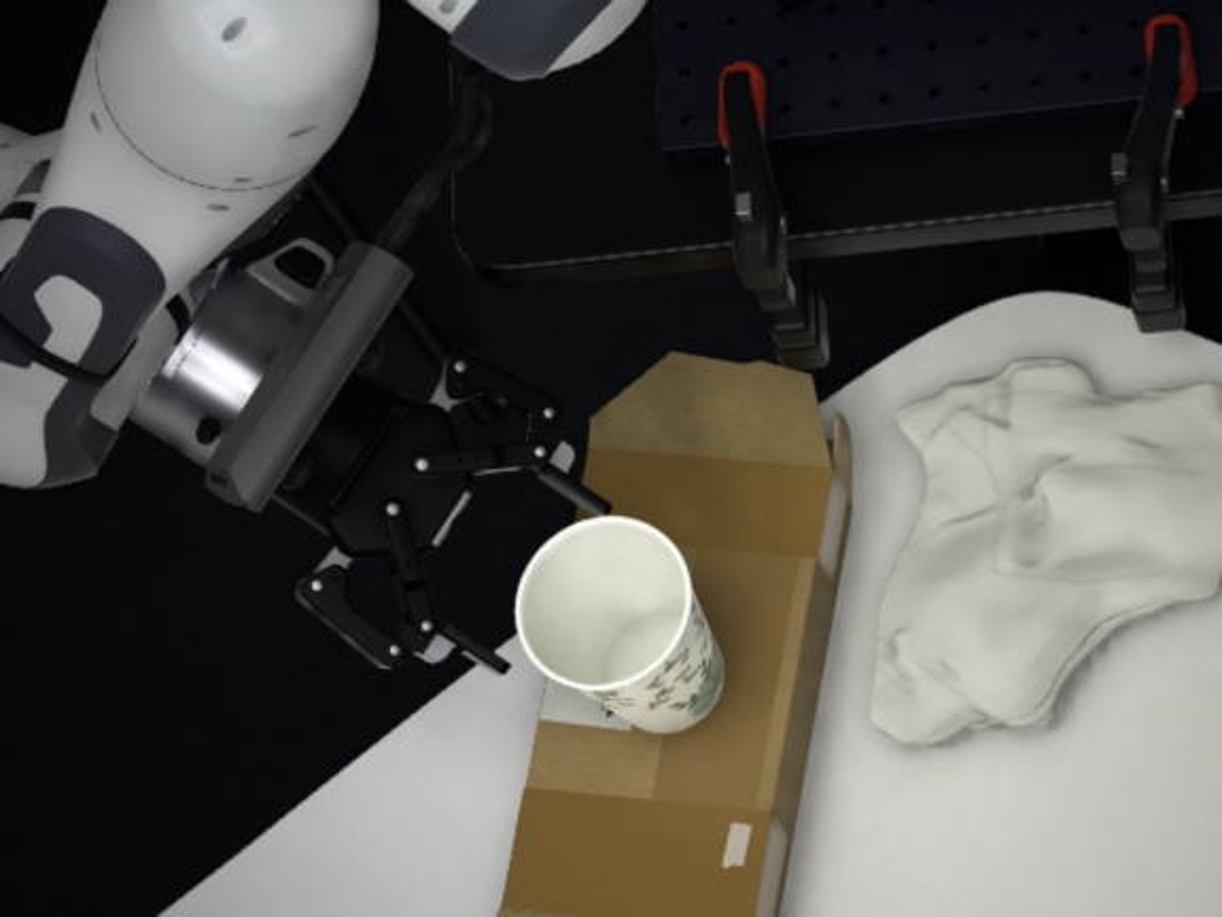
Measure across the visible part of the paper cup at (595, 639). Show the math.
Real span ≈ 8.2 cm
Opposite edges: (535, 663), (697, 599)
Span in the image = √((697 − 535)² + (663 − 599)²) = 174 px
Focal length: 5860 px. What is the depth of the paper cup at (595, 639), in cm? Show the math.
Distance = focal length × real span ÷ span in the image = 5860 × 8.2 ÷ 174 = 276.2 cm
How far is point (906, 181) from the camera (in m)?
2.846
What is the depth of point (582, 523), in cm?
277.9
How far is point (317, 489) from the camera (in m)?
2.743
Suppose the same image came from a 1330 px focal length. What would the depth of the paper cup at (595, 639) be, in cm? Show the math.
Distance = focal length × real span ÷ span in the image = 1330 × 8.2 ÷ 174 = 62.7 cm
